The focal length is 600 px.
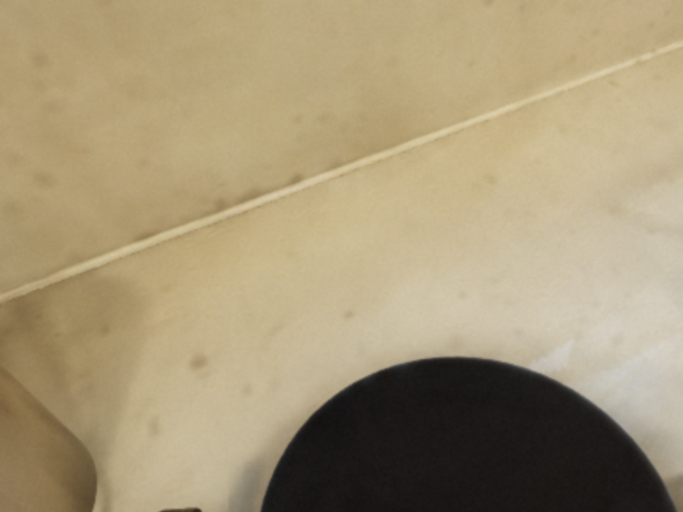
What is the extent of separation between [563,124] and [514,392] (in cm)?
13.1

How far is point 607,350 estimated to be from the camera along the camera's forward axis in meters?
0.14

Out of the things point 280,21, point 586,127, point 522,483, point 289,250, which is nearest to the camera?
point 522,483

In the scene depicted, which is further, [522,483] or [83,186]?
[83,186]

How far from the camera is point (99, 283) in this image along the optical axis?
180mm

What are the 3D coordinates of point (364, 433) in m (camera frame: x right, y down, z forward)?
(0.005, 0.032, 0.111)

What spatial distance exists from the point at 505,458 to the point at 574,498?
0.01 metres

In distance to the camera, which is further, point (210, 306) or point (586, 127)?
point (586, 127)

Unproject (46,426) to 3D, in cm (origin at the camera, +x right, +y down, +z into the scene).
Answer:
(-5.4, 3.2, 12.4)

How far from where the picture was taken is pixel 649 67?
22.9 cm

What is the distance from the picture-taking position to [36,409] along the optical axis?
4.86 inches

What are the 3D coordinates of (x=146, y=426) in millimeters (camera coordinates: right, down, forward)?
(-43, 38, 146)

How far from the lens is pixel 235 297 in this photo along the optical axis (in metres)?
0.17

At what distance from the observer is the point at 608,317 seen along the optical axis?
148mm

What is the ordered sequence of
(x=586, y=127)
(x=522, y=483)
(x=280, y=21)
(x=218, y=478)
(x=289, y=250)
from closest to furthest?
(x=522, y=483)
(x=218, y=478)
(x=280, y=21)
(x=289, y=250)
(x=586, y=127)

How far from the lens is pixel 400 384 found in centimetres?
11.8

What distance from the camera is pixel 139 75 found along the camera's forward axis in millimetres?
154

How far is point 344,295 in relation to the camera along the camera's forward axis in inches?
6.49

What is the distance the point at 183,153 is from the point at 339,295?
2.28 inches

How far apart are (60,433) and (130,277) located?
58 millimetres

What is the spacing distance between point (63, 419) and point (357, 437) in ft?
0.25

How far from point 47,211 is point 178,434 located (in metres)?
0.07

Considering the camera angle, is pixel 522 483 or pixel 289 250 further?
pixel 289 250
